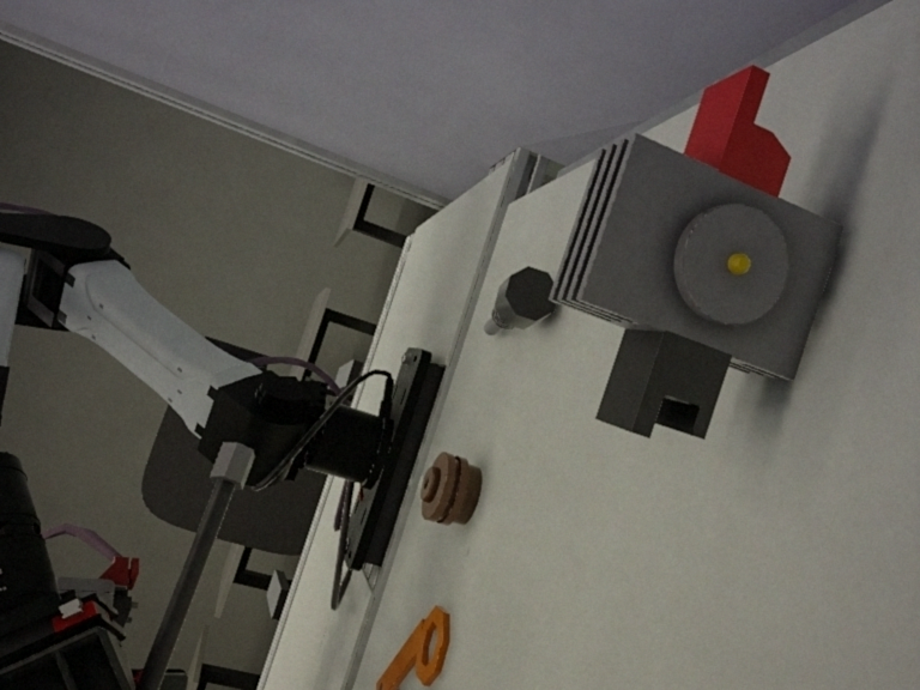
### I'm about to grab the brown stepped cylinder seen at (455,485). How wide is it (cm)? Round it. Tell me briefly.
Maybe 4 cm.

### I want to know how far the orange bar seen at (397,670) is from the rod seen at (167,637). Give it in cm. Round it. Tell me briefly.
Around 16 cm.

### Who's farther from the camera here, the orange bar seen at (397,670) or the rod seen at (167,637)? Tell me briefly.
Farther: the orange bar

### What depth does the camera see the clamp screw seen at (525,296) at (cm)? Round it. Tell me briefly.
44 cm, roughly.

